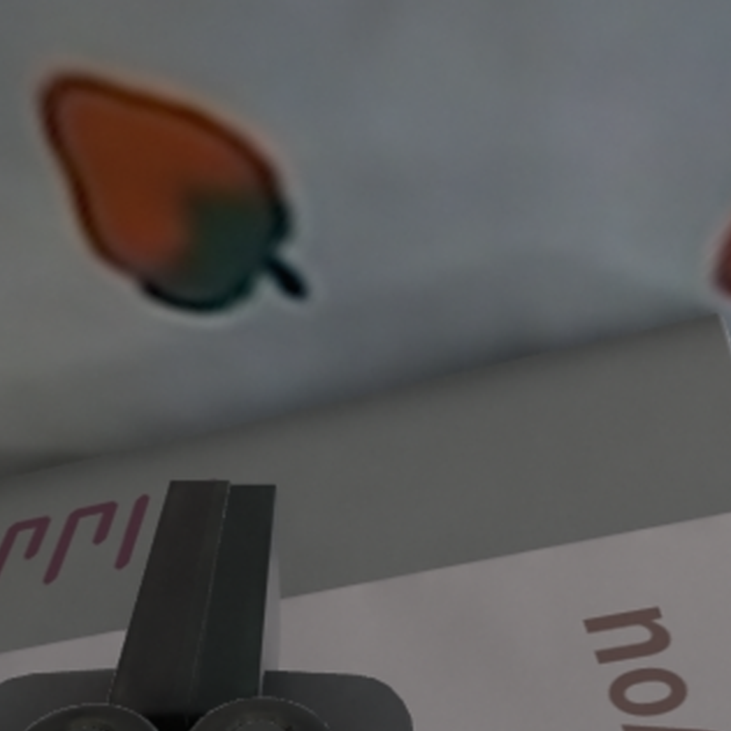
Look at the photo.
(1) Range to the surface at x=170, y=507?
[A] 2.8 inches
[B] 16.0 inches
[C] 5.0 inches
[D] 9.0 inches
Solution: C
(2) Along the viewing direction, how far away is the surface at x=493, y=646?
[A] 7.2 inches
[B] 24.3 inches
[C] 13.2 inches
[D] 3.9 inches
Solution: A
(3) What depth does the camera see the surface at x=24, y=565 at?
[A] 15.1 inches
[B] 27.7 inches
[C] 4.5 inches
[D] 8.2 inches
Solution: D
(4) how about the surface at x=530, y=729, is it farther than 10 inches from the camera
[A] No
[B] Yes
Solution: A
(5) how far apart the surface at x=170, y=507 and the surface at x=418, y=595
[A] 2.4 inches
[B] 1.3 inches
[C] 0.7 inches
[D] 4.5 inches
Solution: A
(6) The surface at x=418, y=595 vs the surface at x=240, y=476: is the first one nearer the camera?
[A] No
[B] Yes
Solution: B
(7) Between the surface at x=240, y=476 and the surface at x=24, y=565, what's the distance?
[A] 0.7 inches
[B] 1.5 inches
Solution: B
